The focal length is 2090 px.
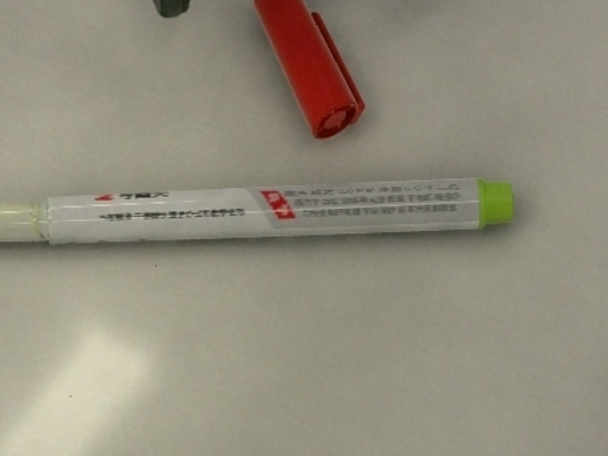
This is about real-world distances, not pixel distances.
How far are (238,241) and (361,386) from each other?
0.148 ft

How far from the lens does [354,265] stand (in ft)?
1.480

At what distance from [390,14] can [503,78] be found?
1.26 inches

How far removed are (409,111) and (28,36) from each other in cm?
9.1

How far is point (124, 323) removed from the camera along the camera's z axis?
1.446 feet

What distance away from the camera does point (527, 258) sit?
0.453 metres

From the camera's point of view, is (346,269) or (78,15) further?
(78,15)

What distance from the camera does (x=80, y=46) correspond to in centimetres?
48.6

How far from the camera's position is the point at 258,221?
44.7 centimetres

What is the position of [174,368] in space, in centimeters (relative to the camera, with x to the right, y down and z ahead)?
(-2.7, 2.9, 43.4)

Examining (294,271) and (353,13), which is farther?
(353,13)

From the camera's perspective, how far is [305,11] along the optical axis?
48.0 centimetres

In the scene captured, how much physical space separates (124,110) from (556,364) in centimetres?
11.5

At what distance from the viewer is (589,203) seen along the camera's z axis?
1.517ft

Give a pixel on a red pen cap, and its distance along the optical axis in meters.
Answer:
(310, 69), 0.468 meters

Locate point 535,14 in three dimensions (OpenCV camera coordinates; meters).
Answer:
(0.055, -0.051, 0.495)

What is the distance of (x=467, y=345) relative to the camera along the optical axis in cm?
44.0

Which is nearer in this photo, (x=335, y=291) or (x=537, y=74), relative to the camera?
(x=335, y=291)
